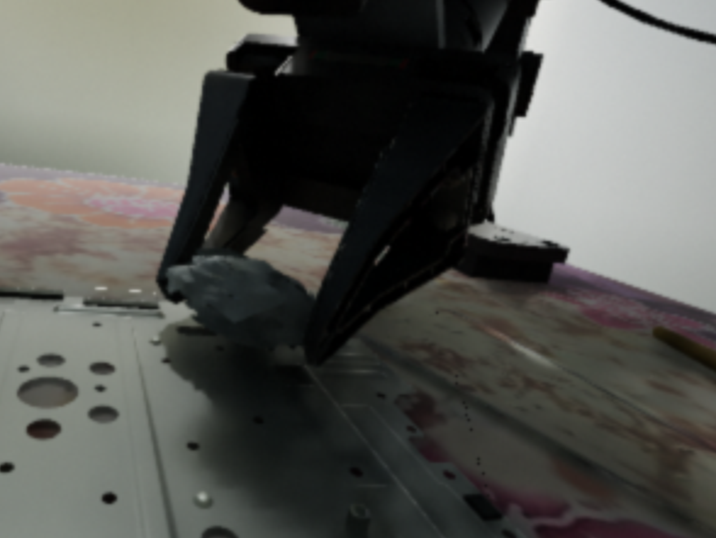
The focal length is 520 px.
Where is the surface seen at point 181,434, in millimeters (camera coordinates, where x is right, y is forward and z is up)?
(-41, 113, -37)

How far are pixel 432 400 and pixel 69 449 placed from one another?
0.11 metres

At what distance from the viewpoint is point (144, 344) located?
148 mm

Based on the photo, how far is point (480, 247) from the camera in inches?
13.72

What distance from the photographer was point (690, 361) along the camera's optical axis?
0.939 ft

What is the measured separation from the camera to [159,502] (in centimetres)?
9.2

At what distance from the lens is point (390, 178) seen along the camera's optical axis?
15.2 cm

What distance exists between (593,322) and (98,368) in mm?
260

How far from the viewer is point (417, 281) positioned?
0.19 meters

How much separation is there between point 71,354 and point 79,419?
31 millimetres

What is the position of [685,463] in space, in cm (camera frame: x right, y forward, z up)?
(8.4, 17.9, -5.2)

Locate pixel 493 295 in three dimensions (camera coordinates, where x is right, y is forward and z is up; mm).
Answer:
(66, 322, -13)

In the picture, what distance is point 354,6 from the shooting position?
14.7 cm

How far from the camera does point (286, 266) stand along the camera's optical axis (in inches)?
10.95

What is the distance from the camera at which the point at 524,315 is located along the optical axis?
0.30 m

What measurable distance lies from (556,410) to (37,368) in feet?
0.52

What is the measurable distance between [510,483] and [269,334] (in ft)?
0.22
